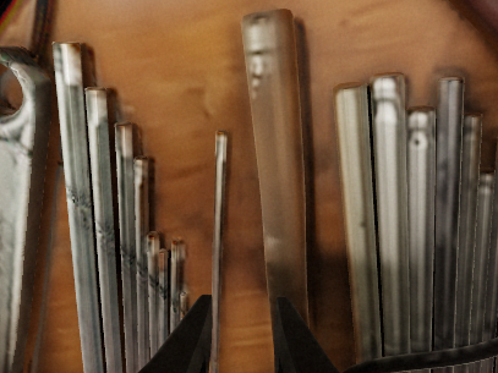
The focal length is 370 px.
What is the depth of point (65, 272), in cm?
14.9
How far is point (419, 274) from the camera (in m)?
0.128
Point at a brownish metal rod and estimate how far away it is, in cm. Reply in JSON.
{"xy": [266, 54], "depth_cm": 10.0}
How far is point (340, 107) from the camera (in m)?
0.109
